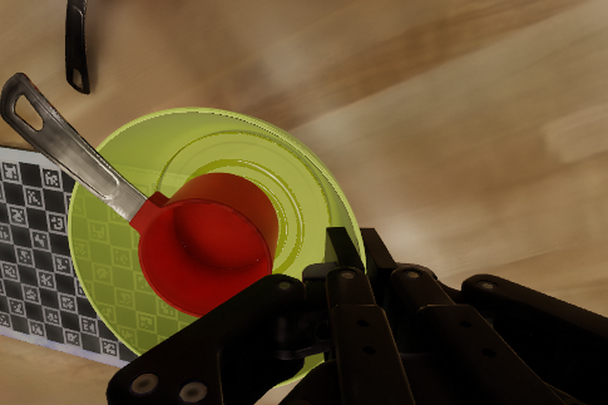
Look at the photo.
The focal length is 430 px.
[request] What's the camera depth reading for the red container near <181, 265>, in centimeters? Tell me briefly.
[reply] Estimated at 19.4 cm.
[request] side-to-side offset of the red container near <181, 265> from fingertips
Use centimeters. Tell me briefly.
[reply] Roughly 7.0 cm to the left.
[request] As viewed from the wrist camera, by how much is the red container near <181, 265> above or below the gripper's line, in centimeters? Answer in a sentence.
[reply] It's 1.6 cm down.
